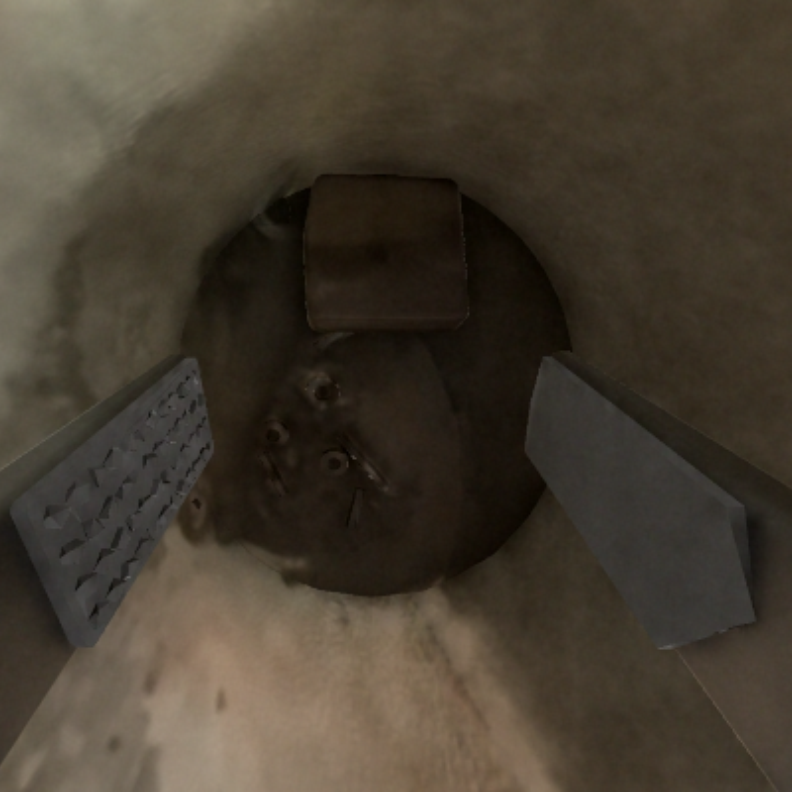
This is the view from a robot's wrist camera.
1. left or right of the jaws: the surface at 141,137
To line up with the surface at 141,137, the gripper must shift left.
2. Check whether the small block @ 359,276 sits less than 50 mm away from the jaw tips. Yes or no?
No.
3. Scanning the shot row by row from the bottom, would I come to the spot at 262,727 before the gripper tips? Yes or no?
Yes.
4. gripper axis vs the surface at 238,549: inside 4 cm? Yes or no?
No.
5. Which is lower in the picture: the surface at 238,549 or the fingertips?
The surface at 238,549 is lower in the picture.
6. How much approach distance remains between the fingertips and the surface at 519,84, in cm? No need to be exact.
Looking down the gripper's axis, the fingertips are behind the surface at 519,84 by 1 cm.
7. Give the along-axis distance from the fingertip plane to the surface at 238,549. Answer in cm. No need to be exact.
The forward distance from the fingertips along the approach axis to the surface at 238,549 is 4 cm.
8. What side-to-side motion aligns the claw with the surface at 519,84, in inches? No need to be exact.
For the fingers to line up with the surface at 519,84, the hand should shift 1 in to the right.
